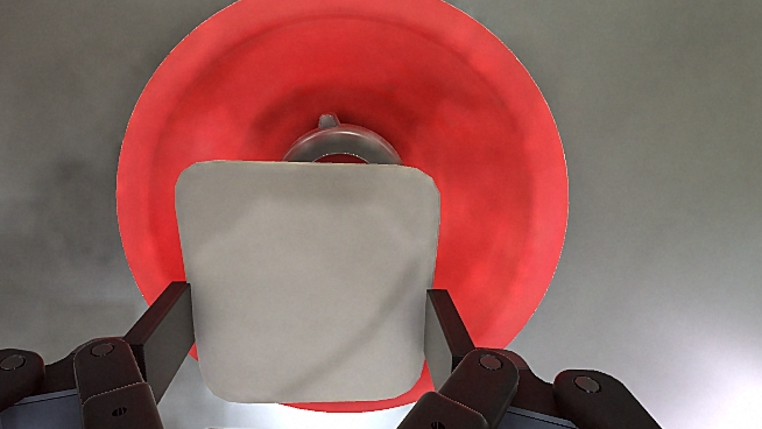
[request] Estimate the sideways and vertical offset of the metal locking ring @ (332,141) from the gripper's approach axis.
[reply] right by 0.6 cm / up by 4.7 cm
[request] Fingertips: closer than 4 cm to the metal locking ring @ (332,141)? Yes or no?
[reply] no
